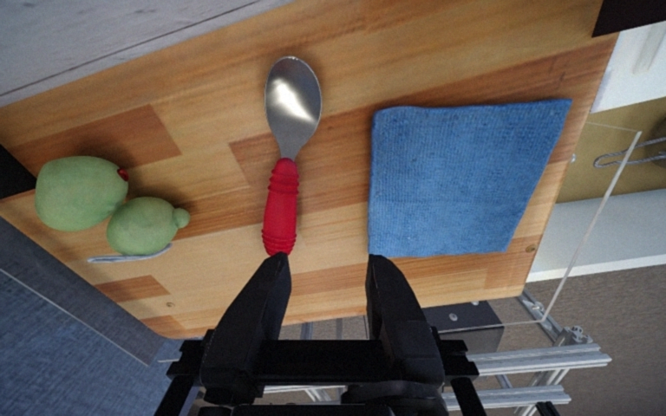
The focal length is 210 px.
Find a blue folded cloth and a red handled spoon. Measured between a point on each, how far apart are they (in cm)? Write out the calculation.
Blue folded cloth: at (444, 179), depth ≈ 12.7 cm
Red handled spoon: at (287, 120), depth ≈ 11.5 cm
Difference in the image plane ≈ 9.9 cm
Depth difference = 12.7 - 11.5 = 1.2 cm
Total distance = √(difference in the image plane² + depth difference²) = √(9.9² + 1.2²) = 10.0 cm
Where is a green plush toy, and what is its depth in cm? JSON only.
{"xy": [86, 185], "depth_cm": 11.1}
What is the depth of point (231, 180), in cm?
13.6
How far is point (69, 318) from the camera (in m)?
0.201
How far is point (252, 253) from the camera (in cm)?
17.1
